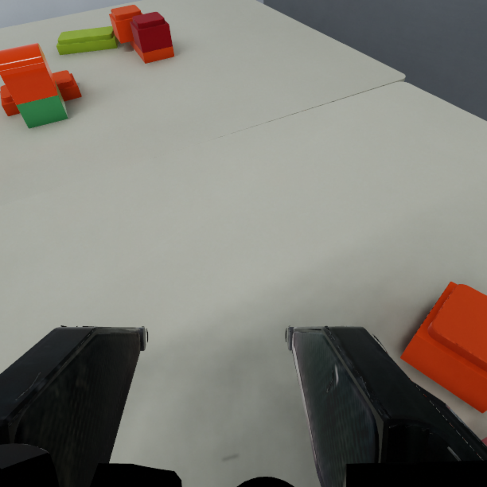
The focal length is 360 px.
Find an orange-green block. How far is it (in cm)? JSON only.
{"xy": [43, 106], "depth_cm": 28.3}
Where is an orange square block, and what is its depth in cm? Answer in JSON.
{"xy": [449, 341], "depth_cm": 12.4}
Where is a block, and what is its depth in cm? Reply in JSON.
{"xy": [126, 26], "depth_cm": 36.9}
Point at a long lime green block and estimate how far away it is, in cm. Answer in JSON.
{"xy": [106, 37], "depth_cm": 38.9}
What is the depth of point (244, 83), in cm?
32.0
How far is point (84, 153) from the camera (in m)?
0.262
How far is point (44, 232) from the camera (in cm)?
20.8
